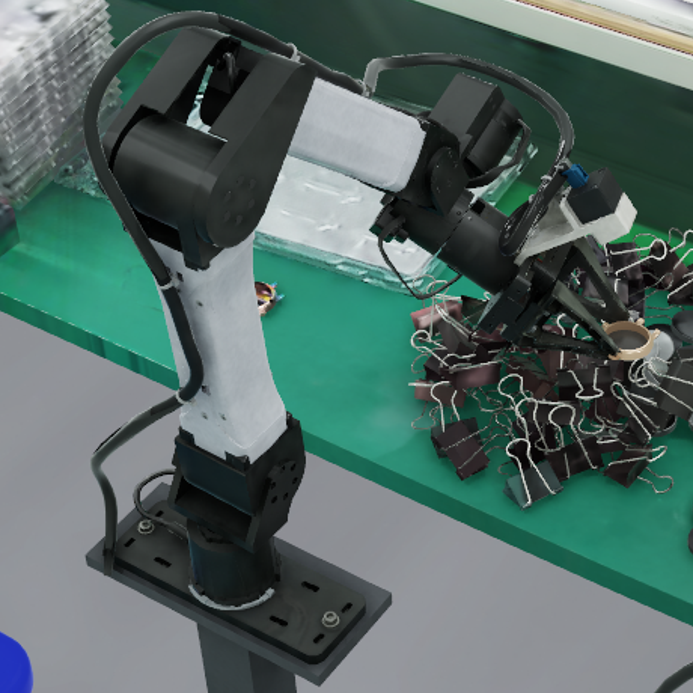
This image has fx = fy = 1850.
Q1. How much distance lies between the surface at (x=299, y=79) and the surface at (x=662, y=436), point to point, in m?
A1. Straight line: 0.53m.

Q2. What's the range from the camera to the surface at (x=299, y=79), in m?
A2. The surface at (x=299, y=79) sits about 1.14m away.

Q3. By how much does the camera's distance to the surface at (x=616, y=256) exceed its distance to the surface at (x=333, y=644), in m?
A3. The surface at (x=616, y=256) sits 0.30m further back.

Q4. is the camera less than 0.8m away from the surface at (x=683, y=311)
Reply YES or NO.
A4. NO

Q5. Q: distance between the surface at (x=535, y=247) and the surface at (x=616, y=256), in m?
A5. Somewhere around 0.28m.

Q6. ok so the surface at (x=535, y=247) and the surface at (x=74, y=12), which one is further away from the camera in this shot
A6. Looks like the surface at (x=74, y=12).

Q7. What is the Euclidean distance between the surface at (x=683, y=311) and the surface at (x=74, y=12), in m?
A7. Somewhere around 0.65m.

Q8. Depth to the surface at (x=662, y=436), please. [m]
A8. The surface at (x=662, y=436) sits about 1.51m away.

